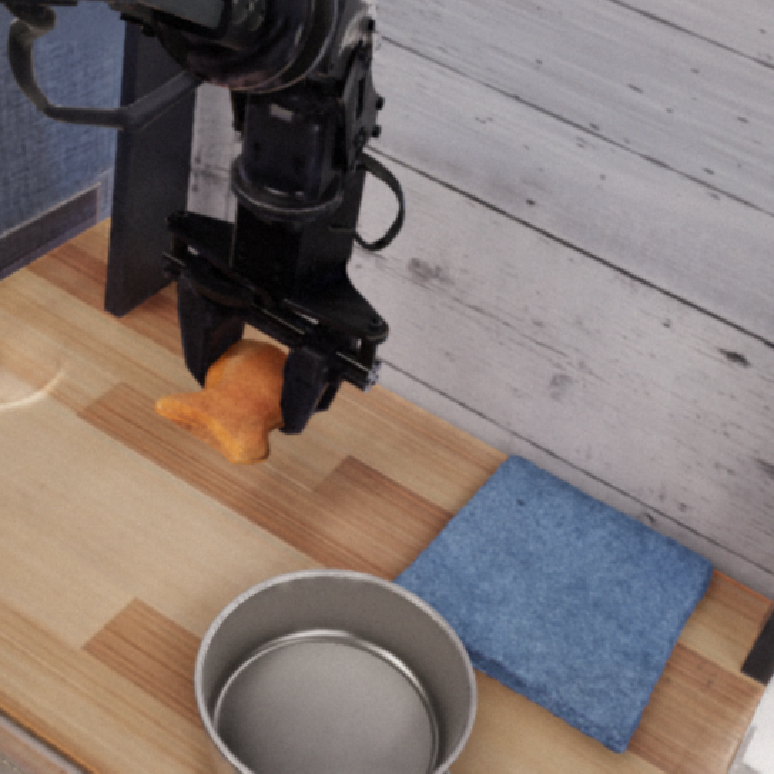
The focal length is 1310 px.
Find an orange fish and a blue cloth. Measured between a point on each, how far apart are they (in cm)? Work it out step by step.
Orange fish: pixel (245, 379), depth ≈ 52.3 cm
Blue cloth: pixel (532, 535), depth ≈ 56.9 cm
Offset across the image ≈ 13.6 cm
Depth offset = 56.9 - 52.3 = 4.6 cm
Total distance = √(offset across the image² + depth offset²) = √(13.6² + 4.6²) = 14.4 cm
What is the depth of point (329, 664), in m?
0.502
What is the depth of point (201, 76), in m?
0.354
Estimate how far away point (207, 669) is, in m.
0.465
